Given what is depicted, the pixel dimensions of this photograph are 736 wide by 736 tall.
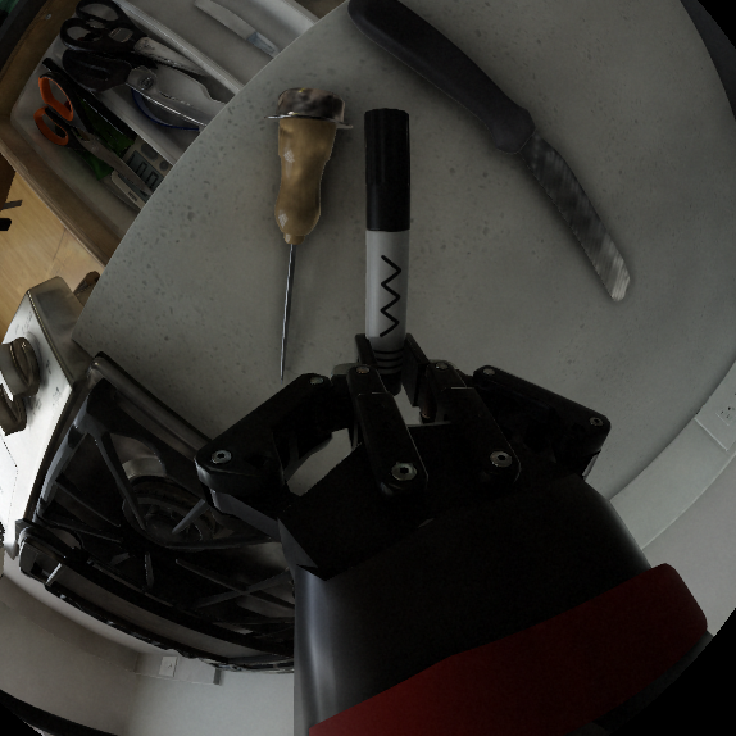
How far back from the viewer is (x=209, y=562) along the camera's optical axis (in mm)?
412

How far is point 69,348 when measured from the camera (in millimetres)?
195

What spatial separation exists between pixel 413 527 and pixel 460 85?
201 millimetres

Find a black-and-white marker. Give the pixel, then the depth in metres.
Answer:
(380, 282), 0.145 metres

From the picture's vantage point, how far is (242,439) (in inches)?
3.54

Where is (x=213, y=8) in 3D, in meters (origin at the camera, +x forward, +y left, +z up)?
(0.178, 0.144, 0.362)

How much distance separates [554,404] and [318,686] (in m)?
0.107

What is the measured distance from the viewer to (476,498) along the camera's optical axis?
7.8 cm

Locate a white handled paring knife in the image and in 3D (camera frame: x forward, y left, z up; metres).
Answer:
(251,32), at (0.204, 0.104, 0.329)

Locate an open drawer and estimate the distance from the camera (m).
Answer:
[78,210], 0.222 m

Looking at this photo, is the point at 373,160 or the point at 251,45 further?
the point at 251,45

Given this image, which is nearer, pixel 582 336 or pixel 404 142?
pixel 404 142

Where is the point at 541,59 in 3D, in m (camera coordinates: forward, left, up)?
(0.140, -0.127, 0.196)

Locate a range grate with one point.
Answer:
(91, 414)

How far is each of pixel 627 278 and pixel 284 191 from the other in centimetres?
27.1

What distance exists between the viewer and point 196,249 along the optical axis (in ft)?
0.596

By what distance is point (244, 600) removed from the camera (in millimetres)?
492

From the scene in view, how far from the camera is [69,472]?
263 mm

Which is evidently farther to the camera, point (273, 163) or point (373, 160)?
point (273, 163)

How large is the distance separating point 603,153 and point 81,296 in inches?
18.03

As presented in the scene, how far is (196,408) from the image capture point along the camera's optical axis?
24.0 centimetres

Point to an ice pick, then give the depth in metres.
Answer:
[312,140], 0.136 metres

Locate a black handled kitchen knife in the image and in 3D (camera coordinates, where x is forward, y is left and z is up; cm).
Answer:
[390, 27], at (11.4, -1.9, 17.5)
